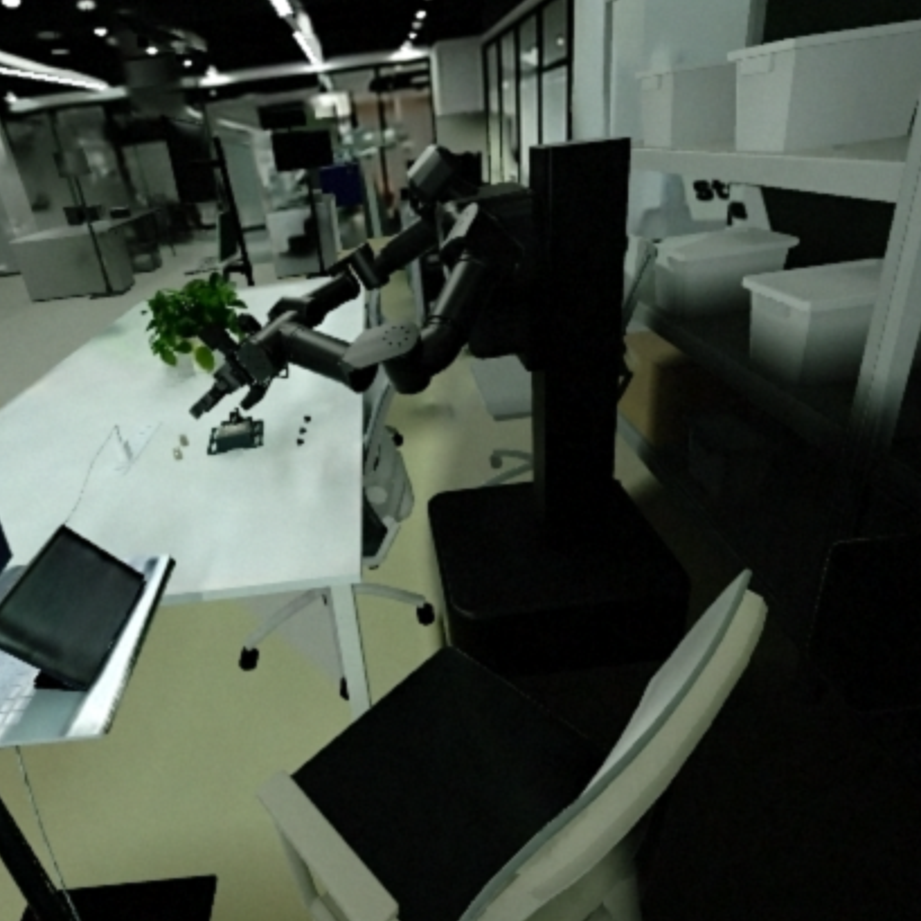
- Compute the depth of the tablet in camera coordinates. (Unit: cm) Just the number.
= 71.3
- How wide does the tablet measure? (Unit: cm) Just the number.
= 14.4
